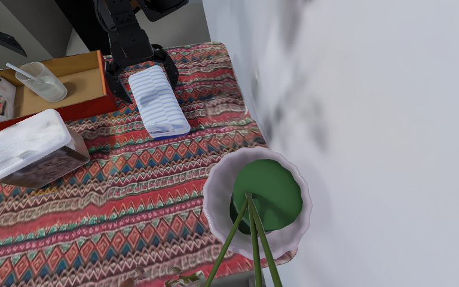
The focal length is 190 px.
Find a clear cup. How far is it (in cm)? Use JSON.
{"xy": [42, 83], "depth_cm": 55.5}
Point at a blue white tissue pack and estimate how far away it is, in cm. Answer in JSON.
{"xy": [147, 87], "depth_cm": 56.1}
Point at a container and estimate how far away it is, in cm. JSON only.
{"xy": [67, 164], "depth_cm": 48.6}
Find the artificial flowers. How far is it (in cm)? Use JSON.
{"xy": [275, 198], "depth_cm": 25.7}
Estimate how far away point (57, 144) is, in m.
0.43
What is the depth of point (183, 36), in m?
1.95
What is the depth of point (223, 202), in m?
0.37
